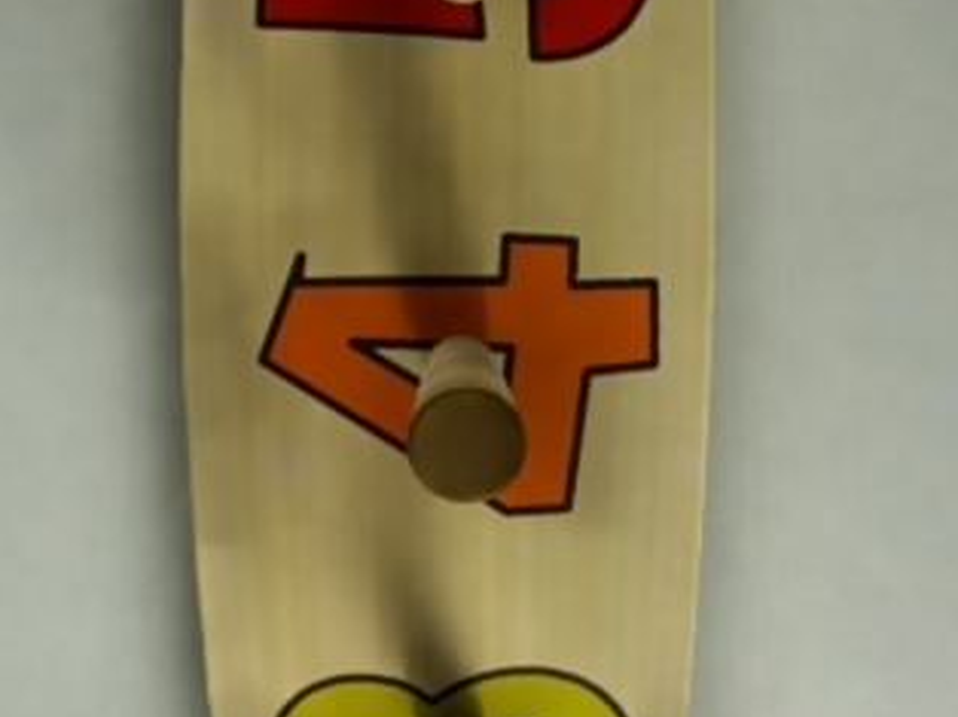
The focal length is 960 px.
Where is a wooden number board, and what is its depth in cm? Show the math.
Location: (474, 202)
Edge pixels: (186, 442), (707, 442)
Size in the image = 707 - 186 = 521 px
Real size ~ 5.4 cm
Depth = focal length * real size / size in the image = 960 * 5.4 / 521 = 10.0 cm
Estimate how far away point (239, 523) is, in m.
0.098
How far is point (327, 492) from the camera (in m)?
0.097
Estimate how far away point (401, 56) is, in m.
0.088
